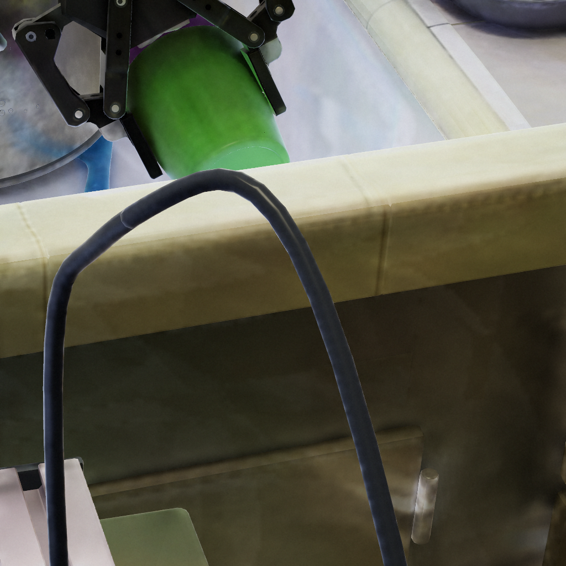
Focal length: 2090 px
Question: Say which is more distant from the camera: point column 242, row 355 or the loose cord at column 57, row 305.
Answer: point column 242, row 355

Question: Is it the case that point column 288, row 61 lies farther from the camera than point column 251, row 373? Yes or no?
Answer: yes

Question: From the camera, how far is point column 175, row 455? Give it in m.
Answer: 1.021 m

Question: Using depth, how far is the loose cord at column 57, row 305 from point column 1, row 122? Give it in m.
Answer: 0.711 m

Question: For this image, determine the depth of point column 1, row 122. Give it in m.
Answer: 1.229 m

